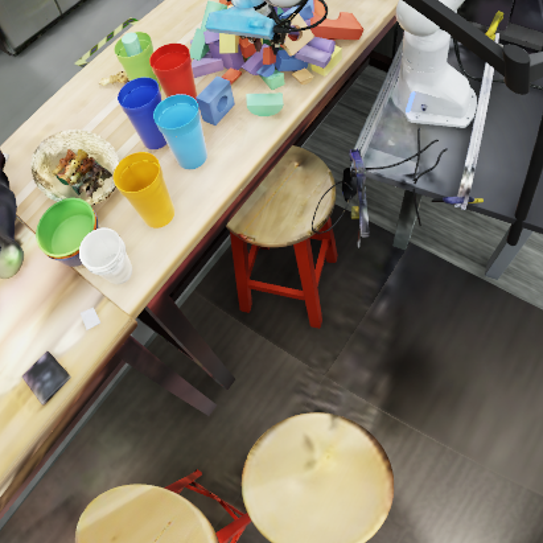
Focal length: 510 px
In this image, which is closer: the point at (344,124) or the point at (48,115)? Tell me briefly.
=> That's the point at (48,115).
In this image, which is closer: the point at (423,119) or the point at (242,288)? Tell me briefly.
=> That's the point at (423,119).
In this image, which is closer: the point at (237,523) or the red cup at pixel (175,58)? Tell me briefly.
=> That's the red cup at pixel (175,58).
